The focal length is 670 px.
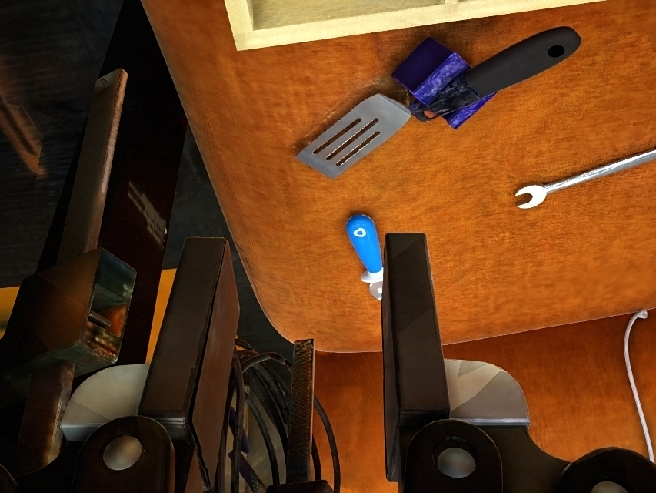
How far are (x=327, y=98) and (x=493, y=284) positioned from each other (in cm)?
28.6

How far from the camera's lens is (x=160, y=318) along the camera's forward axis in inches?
59.04

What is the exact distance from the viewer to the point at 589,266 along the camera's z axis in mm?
656

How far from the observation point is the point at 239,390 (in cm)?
47.7

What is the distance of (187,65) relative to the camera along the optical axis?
49.8cm

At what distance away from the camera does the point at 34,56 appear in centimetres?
96.5

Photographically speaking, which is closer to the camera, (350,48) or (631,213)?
(350,48)

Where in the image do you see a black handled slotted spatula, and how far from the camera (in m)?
[459,88], 0.420 m

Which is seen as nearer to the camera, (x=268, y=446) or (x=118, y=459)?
(x=118, y=459)

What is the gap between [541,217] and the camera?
59.3 cm

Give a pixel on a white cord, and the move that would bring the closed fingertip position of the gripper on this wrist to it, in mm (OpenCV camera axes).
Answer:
(640, 313), offset (348, 69, 608)

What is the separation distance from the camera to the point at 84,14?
91.5 cm

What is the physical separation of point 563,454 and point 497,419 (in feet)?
2.340

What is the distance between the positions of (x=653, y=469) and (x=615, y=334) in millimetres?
724

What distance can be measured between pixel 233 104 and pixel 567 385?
0.486 m

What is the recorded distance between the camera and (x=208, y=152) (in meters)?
0.578

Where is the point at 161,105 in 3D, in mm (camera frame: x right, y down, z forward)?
(-149, -126, 605)

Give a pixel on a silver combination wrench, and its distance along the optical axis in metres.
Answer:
(536, 190), 0.557 metres

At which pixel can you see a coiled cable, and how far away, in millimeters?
[239,385], 480 millimeters

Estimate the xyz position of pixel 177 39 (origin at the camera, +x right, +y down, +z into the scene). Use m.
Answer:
(-0.107, -0.147, 0.481)

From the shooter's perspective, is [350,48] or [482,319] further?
[482,319]
